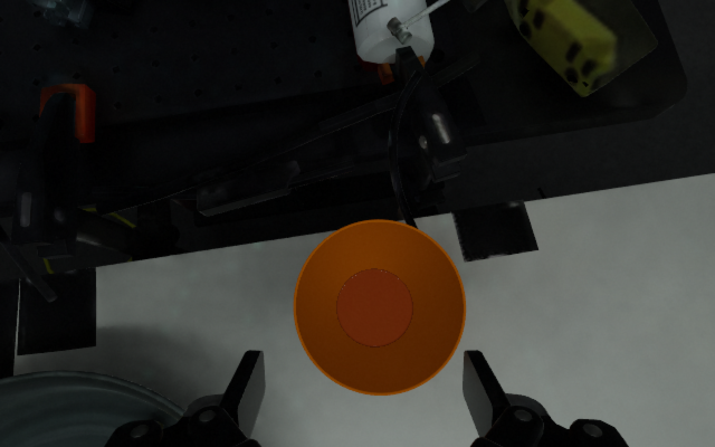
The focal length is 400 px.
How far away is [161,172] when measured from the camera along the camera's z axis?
25.6cm

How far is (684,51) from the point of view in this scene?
117.3cm

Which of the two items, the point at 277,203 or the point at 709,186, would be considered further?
the point at 277,203

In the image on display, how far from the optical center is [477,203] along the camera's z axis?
3.539 feet

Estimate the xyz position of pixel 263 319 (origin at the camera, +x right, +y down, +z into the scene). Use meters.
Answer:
(-0.060, 0.061, 0.258)

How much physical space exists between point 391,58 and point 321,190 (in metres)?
0.670

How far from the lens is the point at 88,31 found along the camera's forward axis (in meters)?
0.264

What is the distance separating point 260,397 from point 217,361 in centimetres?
10.0

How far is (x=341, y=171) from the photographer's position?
23.9cm

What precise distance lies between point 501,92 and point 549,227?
3.73 inches

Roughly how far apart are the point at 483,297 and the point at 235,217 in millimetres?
831

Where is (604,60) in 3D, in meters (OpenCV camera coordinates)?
(0.133, -0.087, 0.216)

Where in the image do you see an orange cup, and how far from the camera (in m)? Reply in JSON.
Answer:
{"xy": [345, 296], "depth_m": 0.258}

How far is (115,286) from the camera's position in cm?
26.4

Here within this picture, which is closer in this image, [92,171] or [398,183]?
[398,183]

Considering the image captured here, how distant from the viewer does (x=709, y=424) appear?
0.240 meters

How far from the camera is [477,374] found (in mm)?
151

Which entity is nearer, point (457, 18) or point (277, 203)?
point (457, 18)
